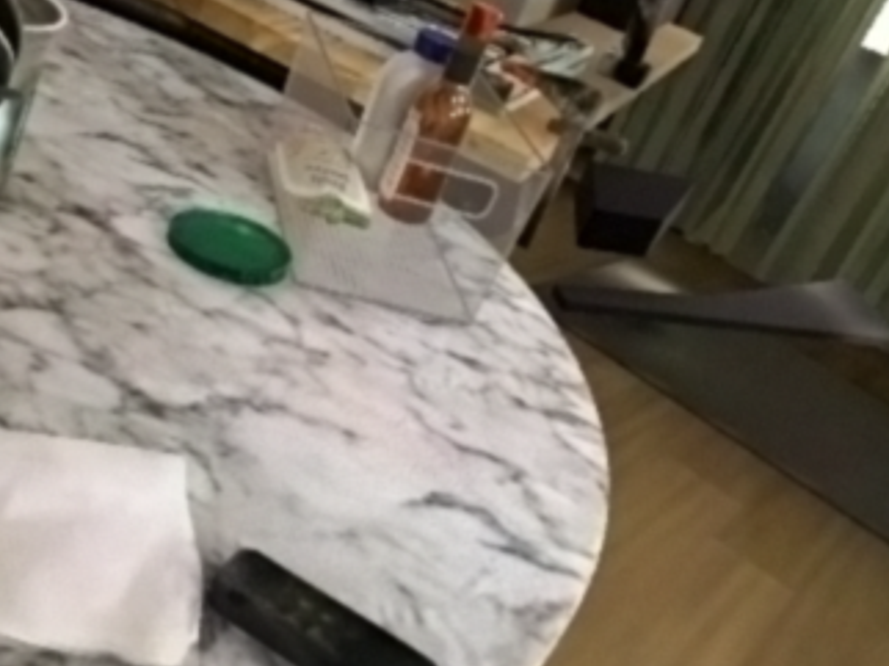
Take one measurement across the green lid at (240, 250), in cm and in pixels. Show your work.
Physical size ~ 8.8 cm
Edges: (168, 227), (289, 267)
Size in pixels = sqrt((289 - 168)**2 + (267 - 227)**2) = 127 px
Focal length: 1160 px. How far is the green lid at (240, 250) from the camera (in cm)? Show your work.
Depth = focal length * physical size / size in pixels = 1160 * 8.8 / 127 = 80.4 cm
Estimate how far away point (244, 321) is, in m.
0.739
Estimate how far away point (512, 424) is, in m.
0.741
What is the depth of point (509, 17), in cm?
152.5
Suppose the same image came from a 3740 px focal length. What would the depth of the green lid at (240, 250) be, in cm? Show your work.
Depth = focal length * physical size / size in pixels = 3740 * 8.8 / 127 = 259.1 cm
